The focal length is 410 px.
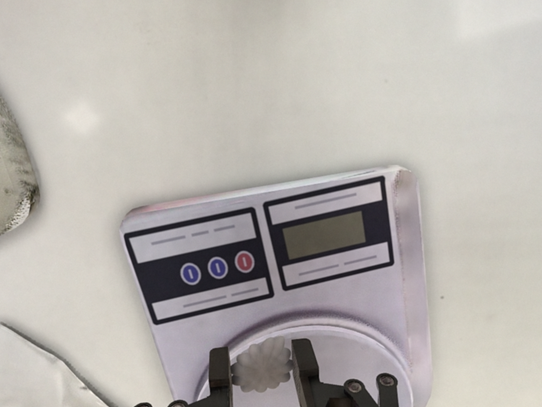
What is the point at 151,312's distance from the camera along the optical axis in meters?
0.235

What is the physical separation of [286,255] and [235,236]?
1.25 inches

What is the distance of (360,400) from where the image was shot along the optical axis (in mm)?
139

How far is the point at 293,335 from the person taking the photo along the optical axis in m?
0.231

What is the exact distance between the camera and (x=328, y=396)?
0.145 m

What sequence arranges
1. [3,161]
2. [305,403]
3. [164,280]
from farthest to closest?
1. [164,280]
2. [3,161]
3. [305,403]

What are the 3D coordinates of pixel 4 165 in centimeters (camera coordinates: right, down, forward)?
(-13.1, -1.8, 20.0)

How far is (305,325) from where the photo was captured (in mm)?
250

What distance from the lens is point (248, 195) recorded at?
225 millimetres

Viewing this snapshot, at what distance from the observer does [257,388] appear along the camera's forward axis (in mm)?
168

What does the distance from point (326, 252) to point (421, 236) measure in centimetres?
5.7

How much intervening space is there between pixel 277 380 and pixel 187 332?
9.1cm

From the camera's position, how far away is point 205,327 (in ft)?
0.795

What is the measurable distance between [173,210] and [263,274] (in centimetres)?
6.3

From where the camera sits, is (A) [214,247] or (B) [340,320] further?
(B) [340,320]

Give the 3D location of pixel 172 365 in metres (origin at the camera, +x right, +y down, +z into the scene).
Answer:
(-0.060, 0.098, 0.247)

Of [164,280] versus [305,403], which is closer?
[305,403]
